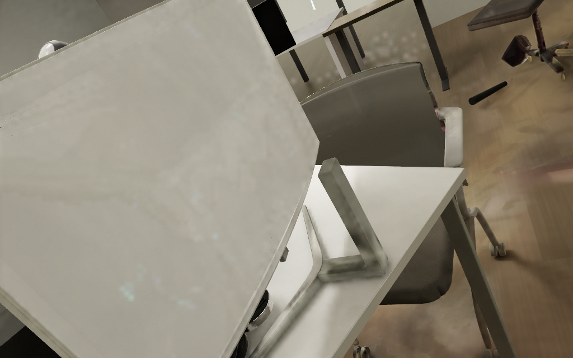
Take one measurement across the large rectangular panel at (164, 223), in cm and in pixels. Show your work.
Physical size ≈ 42.4 cm
Opposite edges: (71, 43), (232, 353)
Apparent size = sqrt((232 - 71)^2 + (353 - 43)^2) = 349 px
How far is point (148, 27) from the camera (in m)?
0.545
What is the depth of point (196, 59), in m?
0.598
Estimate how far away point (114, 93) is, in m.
0.470
